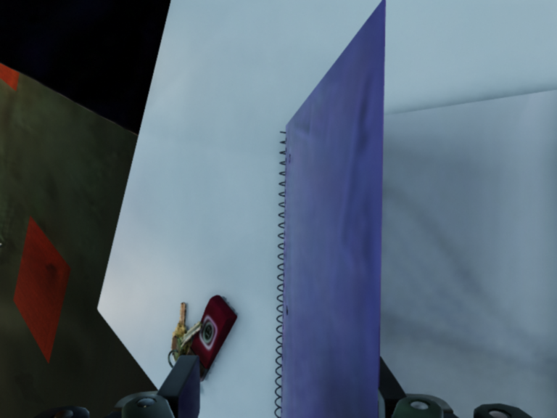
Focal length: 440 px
the point at [521, 78] camera depth (m)	0.24
measured depth of the point at [322, 118] (m)	0.21
shallower of the point at [99, 64] and the keys at [213, 334]	keys at [213, 334]
the point at [456, 335] → the keys at [213, 334] length (m)	0.21
farthest of the point at [456, 335] and the point at [366, 25]	point at [456, 335]
measured depth of the point at [440, 315] (m)	0.25
the point at [372, 244] depth estimate (m)	0.14
spatial distance the point at [366, 25] to the point at [521, 78] (m)	0.13
